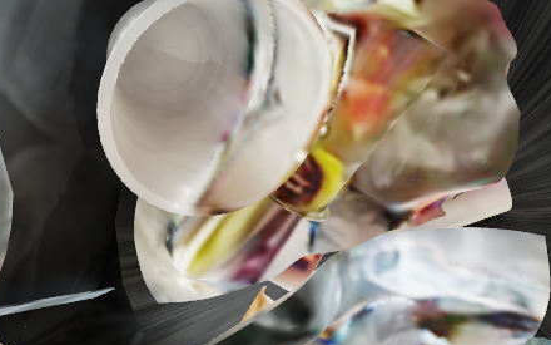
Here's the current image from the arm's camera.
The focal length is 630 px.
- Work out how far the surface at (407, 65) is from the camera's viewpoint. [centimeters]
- Approximately 25 centimeters.
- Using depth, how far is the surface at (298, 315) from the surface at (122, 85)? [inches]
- Approximately 5 inches.
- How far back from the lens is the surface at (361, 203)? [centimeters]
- Approximately 32 centimeters.
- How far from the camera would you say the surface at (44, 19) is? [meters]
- Approximately 0.28 meters.
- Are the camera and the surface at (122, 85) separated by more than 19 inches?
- No.
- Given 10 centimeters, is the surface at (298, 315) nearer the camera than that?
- No.
